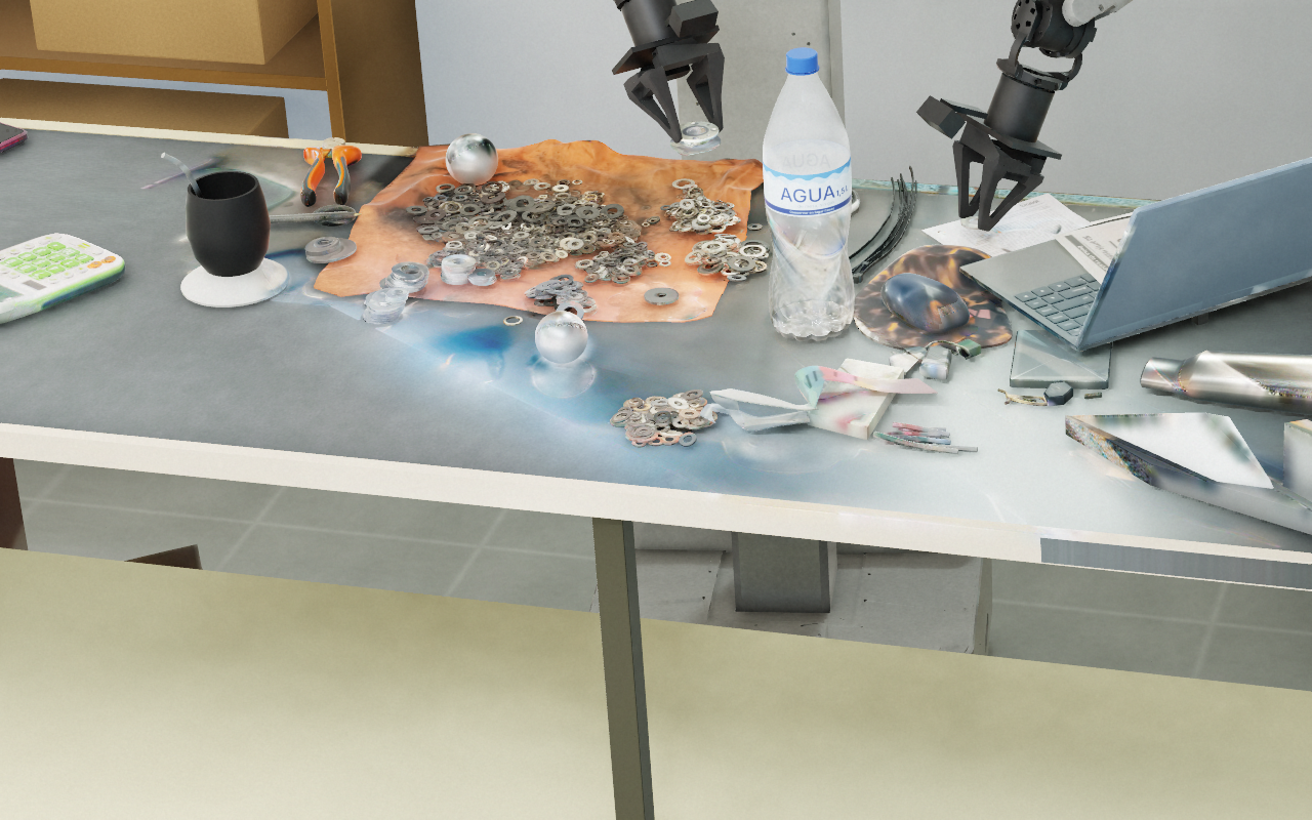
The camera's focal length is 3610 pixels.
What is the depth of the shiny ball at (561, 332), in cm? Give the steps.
Real size: about 5.1 cm
Edge pixels: (561, 310), (561, 363)
Apparent size = 363 - 310 = 53 px
Distance from the camera = focal length * real size / apparent size = 3610 * 5.1 / 53 = 347.4 cm
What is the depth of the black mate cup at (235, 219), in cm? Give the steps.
Real size: about 14.1 cm
Edge pixels: (235, 171), (235, 306)
Apparent size = 306 - 171 = 135 px
Distance from the camera = focal length * real size / apparent size = 3610 * 14.1 / 135 = 377.0 cm
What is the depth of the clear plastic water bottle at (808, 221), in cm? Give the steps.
Real size: about 26.5 cm
Edge pixels: (802, 75), (814, 340)
Apparent size = sqrt((814 - 802)^2 + (340 - 75)^2) = 265 px
Distance from the camera = focal length * real size / apparent size = 3610 * 26.5 / 265 = 361.0 cm
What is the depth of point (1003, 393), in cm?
337.3
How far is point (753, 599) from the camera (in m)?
4.629
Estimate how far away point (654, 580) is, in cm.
471.7
